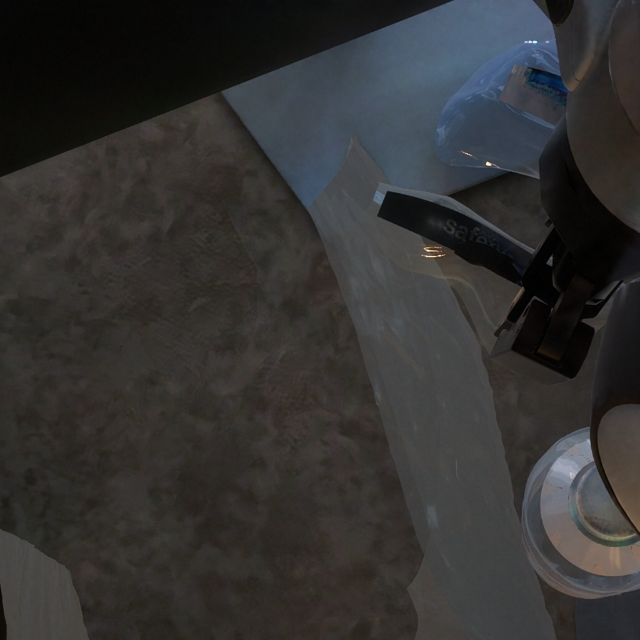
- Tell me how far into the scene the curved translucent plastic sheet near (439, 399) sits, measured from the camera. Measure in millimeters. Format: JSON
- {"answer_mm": 639}
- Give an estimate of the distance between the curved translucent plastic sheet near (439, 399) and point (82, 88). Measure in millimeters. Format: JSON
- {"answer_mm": 220}
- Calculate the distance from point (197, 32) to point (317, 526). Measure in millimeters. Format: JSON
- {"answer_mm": 260}
